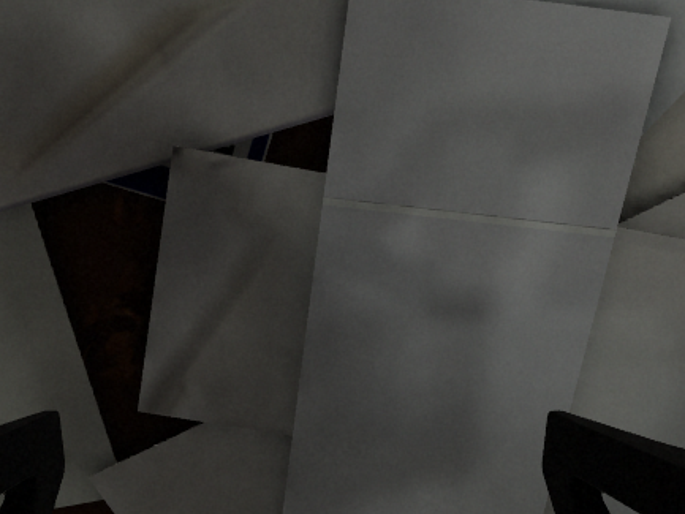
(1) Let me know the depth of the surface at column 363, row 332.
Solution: It's about 24.4 centimetres away.
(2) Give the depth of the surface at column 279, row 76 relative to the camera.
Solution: I'd say 22.3 centimetres.
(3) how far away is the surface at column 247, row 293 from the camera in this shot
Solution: The surface at column 247, row 293 sits about 24.0 centimetres away.
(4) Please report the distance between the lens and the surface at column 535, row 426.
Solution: 26.0 centimetres.
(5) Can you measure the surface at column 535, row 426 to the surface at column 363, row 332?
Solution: Around 7.2 centimetres.
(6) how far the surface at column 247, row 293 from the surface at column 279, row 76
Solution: I get 7.2 centimetres.
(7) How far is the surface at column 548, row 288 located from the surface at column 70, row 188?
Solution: Approximately 16.3 centimetres.
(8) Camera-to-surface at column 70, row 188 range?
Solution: Looks like 23.1 centimetres.
